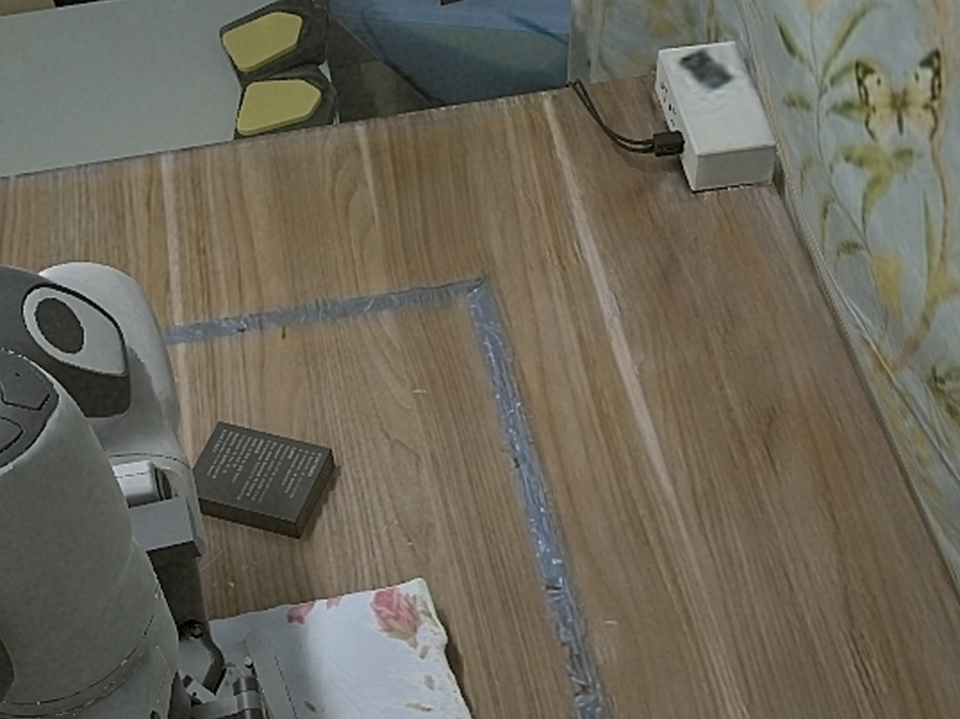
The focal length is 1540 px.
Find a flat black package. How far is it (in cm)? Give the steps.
Location: (266, 475)
Endpoints: (194, 463), (321, 495)
Size in pixels = sqrt((321 - 194)^2 + (495 - 463)^2) = 131 px
Physical size ≈ 9.6 cm
Distance = focal length * physical size / size in pixels = 1540 * 9.6 / 131 = 112.9 cm
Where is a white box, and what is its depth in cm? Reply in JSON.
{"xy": [743, 134], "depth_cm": 129.5}
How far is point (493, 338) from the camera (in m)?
1.230
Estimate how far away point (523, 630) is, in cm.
106.8
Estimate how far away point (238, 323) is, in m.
1.248
